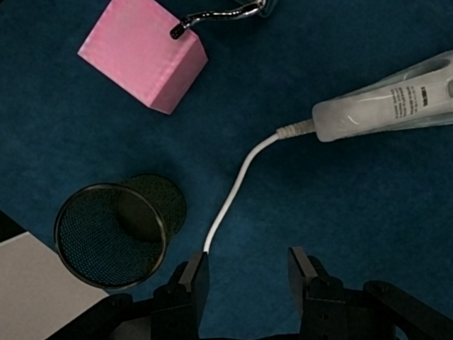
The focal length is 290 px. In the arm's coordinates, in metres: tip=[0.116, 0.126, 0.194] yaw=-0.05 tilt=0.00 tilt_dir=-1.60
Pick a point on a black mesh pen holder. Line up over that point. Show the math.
Black mesh pen holder: pixel (145, 206)
Where the gripper would land: (246, 200)
Offset right in the image ≈ -0.111 m
Offset up in the image ≈ -0.001 m
Image right, in the arm's axes = (cos(yaw), sin(yaw)) = (cos(-0.05), sin(-0.05)) = (0.999, -0.050)
Image up, in the arm's axes = (-sin(yaw), cos(yaw)) = (0.050, 0.999)
Move = offset right · image right + offset up · image up = -0.111 · (0.999, -0.050) + (-0.001) · (0.050, 0.999) = (-0.111, 0.005) m
New position = tip + move = (0.116, 0.126) + (-0.111, 0.005) = (0.005, 0.131) m
Distance to move = √((-0.111)² + 0.005²) = 0.111 m
Already lined up (within 0.02 m)? 0.111 ≥ 0.02, so no
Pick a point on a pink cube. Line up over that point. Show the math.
Pink cube: pixel (146, 61)
Where the gripper would land: (246, 200)
Offset right in the image ≈ -0.076 m
Offset up in the image ≈ 0.132 m
Image right, in the arm's axes = (cos(yaw), sin(yaw)) = (cos(-0.05), sin(-0.05)) = (0.999, -0.050)
Image up, in the arm's axes = (-sin(yaw), cos(yaw)) = (0.050, 0.999)
Move = offset right · image right + offset up · image up = -0.076 · (0.999, -0.050) + 0.132 · (0.050, 0.999) = (-0.069, 0.136) m
New position = tip + move = (0.116, 0.126) + (-0.069, 0.136) = (0.047, 0.262) m
Distance to move = √((-0.069)² + 0.136²) = 0.153 m
Already lined up (within 0.02 m)? 0.153 ≥ 0.02, so no
